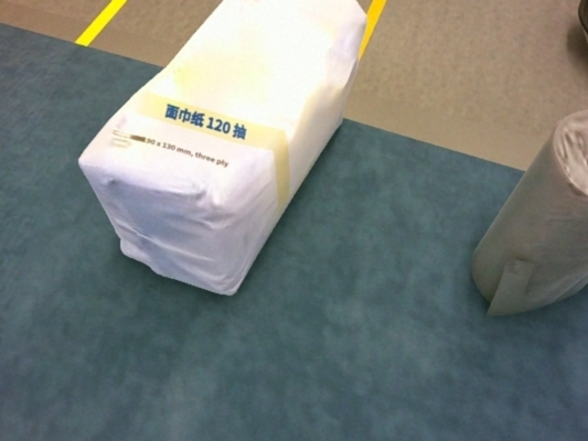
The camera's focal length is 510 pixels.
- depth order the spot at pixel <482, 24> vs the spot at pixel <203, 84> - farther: The spot at pixel <482, 24>
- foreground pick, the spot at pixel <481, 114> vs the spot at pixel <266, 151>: The spot at pixel <266, 151>
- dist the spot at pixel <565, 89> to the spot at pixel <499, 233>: 1.45 m
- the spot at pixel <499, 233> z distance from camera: 0.31 m
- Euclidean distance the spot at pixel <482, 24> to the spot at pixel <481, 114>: 0.41 m
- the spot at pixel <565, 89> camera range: 1.52 m
